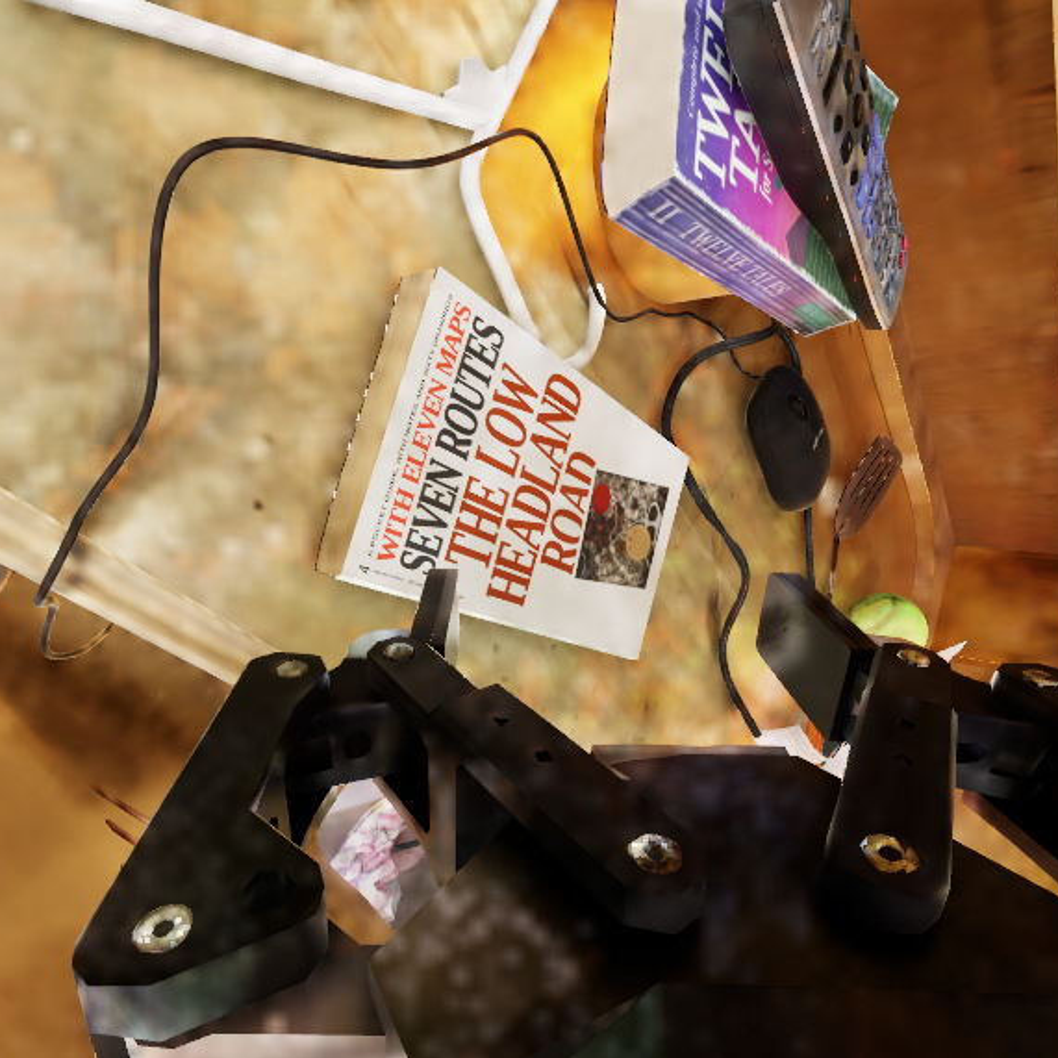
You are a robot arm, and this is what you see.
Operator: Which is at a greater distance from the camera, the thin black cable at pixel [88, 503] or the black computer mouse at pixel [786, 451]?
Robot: black computer mouse
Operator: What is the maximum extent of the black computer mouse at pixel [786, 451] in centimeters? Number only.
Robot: 9.7
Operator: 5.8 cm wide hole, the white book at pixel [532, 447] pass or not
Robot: no
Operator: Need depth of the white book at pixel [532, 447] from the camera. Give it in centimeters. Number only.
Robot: 26.0
